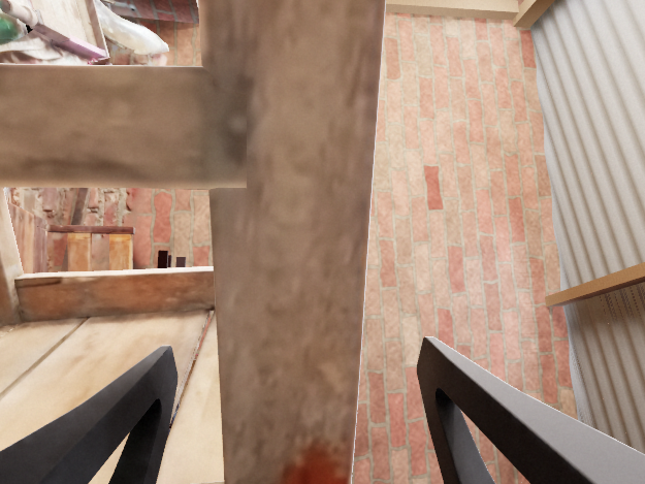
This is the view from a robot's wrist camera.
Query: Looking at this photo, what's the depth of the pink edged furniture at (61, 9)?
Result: 139.3 centimetres.
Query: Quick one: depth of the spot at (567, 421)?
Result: 6.5 centimetres.
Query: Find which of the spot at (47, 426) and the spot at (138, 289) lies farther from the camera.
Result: The spot at (138, 289).
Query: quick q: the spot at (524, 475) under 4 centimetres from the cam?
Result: No.
